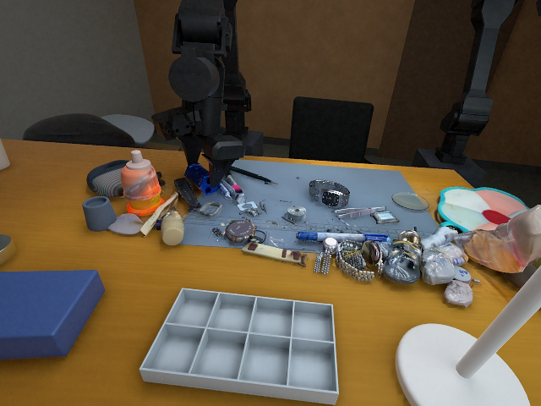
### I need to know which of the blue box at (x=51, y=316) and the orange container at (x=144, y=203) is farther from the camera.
the orange container

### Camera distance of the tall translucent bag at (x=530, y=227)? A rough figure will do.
30 cm

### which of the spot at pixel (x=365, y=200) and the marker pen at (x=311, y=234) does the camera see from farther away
the spot at pixel (x=365, y=200)

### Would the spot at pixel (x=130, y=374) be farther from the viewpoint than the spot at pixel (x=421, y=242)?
no

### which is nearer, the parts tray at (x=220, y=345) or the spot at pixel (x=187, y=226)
the parts tray at (x=220, y=345)

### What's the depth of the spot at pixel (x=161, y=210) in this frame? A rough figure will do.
47 cm

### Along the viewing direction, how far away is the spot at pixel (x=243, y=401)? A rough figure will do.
24 cm

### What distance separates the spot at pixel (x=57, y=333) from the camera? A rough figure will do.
26 cm

